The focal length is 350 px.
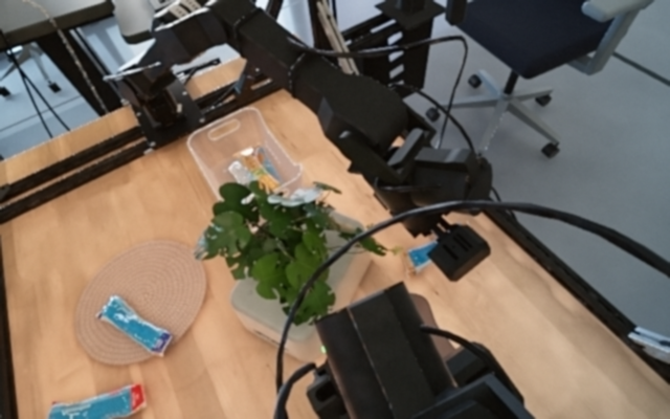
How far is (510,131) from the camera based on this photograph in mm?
1832

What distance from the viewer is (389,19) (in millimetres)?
881

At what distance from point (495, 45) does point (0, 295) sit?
158.1cm

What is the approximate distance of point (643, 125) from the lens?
1776 mm

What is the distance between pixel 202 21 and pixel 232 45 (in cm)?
3.6

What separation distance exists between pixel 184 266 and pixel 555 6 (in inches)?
65.32

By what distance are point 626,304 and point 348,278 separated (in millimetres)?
1410

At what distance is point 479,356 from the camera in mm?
165

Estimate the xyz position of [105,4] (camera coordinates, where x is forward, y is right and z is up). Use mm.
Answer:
(753, -495, 441)

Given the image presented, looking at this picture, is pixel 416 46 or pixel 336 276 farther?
pixel 336 276

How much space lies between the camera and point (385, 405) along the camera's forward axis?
0.16m

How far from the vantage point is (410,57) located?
0.97m

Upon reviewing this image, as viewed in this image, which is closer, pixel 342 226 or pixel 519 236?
pixel 342 226

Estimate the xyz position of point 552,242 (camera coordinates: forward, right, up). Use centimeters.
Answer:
(148.4, 92.1, -14.0)

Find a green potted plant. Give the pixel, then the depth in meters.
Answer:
(282,258), 0.364 meters

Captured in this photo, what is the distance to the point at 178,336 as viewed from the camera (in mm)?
502

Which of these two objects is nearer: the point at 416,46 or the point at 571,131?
the point at 416,46

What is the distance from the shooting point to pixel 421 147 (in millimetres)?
351

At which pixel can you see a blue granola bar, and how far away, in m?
(134, 329), 0.491 m
